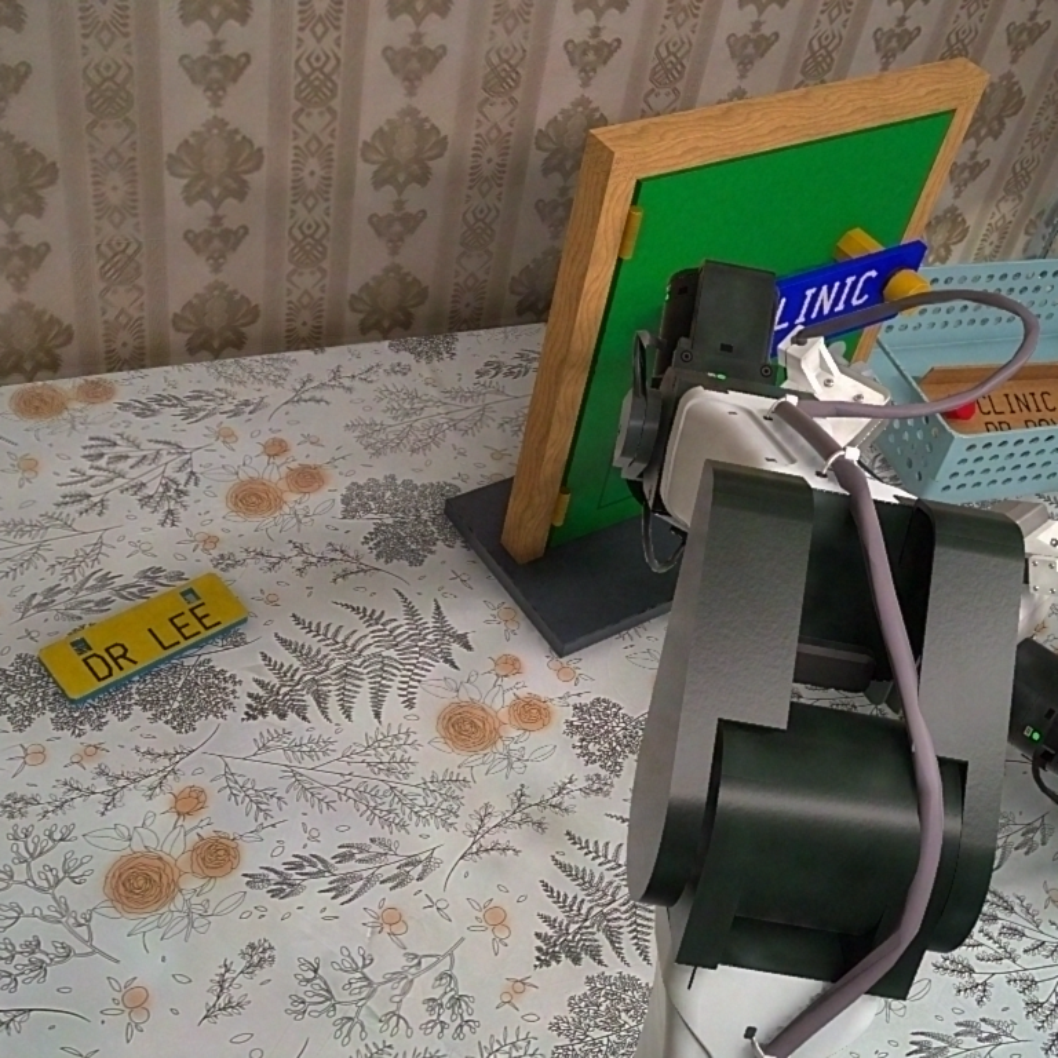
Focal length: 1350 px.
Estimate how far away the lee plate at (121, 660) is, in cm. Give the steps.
Physical size: about 12.5 cm
Edge pixels: (52, 680), (233, 593)
Size in the image = sqrt((233 - 52)^2 + (680 - 593)^2) = 201 px
Depth = focal length * physical size / size in the image = 1350 * 12.5 / 201 = 84.0 cm
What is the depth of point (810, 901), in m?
0.36
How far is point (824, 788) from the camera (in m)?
0.36
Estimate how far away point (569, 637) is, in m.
0.89
